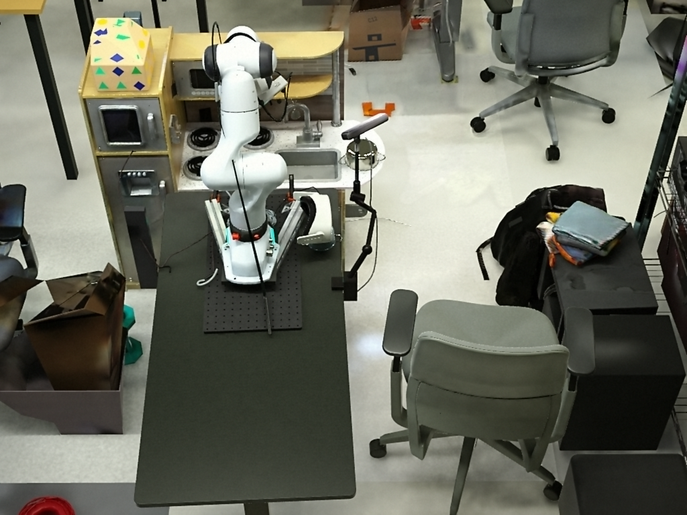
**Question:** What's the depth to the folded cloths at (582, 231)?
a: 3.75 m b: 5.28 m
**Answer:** a

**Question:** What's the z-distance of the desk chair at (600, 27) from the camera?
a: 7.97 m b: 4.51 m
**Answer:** b

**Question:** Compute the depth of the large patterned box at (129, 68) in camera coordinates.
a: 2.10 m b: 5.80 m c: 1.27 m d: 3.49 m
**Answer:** d

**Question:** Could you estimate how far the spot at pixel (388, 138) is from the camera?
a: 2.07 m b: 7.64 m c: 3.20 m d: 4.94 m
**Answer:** d

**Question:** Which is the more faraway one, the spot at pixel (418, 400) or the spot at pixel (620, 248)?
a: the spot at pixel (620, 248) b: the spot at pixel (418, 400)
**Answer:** a

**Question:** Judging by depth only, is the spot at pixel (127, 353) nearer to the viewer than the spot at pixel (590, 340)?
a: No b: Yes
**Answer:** a

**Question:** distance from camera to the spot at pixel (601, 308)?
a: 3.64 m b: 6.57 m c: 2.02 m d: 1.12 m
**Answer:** a

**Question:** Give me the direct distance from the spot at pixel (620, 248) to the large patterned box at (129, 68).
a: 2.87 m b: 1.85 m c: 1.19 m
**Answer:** b

